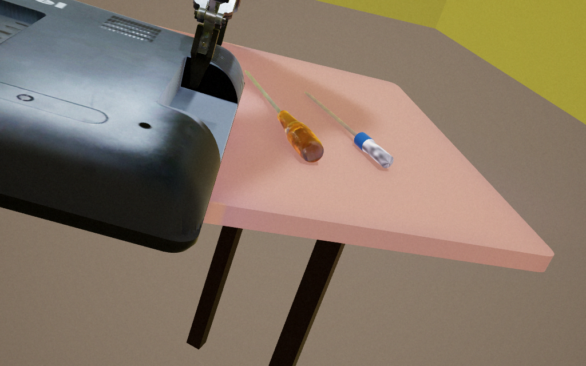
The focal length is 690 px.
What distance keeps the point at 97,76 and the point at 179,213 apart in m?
0.162

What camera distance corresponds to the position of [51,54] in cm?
54.2

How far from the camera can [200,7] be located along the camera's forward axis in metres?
0.612

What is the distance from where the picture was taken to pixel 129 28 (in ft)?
2.172

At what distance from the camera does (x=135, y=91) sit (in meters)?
0.527

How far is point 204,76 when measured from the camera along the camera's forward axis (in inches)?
25.62

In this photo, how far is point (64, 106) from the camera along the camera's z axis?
0.465 meters

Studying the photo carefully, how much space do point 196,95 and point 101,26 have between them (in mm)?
109

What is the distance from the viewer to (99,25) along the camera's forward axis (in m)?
0.642

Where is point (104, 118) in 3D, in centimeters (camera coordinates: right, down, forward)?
(-12.9, -4.4, 46.7)

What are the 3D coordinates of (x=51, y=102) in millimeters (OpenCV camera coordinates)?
(-164, -55, 466)

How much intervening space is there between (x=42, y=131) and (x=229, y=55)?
0.986 ft

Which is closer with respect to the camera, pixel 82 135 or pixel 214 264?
pixel 82 135

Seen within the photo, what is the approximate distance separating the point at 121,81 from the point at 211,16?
0.118 metres

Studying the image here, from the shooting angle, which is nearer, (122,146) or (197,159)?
(122,146)

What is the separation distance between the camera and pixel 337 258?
64.5 centimetres

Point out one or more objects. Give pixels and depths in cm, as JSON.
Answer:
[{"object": "silver handled screwdriver", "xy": [368, 145], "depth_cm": 69.1}, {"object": "orange handled screwdriver", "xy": [298, 133], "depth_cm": 64.2}]

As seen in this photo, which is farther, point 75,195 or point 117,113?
point 117,113
